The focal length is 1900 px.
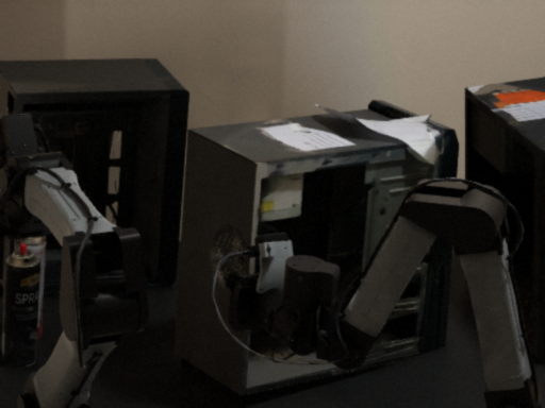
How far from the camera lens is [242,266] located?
8.847 feet

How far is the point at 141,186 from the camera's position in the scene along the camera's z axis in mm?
3219

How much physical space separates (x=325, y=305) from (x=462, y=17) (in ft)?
3.061

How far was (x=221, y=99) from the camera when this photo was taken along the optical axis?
332.5 centimetres

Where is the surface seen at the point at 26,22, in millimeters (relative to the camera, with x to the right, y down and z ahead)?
(-420, -310, 3247)

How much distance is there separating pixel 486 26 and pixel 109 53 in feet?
2.161

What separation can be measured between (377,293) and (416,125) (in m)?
0.414

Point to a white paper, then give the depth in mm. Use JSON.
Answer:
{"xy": [409, 130], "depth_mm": 2824}

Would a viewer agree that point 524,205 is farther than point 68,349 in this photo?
Yes

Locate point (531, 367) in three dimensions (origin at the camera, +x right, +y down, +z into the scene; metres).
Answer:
(0.341, 0.215, 2.507)

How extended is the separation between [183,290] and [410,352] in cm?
37.1

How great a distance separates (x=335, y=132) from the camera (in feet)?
9.250

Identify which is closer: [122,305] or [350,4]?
[122,305]

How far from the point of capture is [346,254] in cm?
293.3

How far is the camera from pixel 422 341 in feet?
9.621

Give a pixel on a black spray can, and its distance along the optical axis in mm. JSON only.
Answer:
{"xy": [25, 327], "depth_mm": 2824}

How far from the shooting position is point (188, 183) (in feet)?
9.131

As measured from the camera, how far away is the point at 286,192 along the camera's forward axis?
2693mm
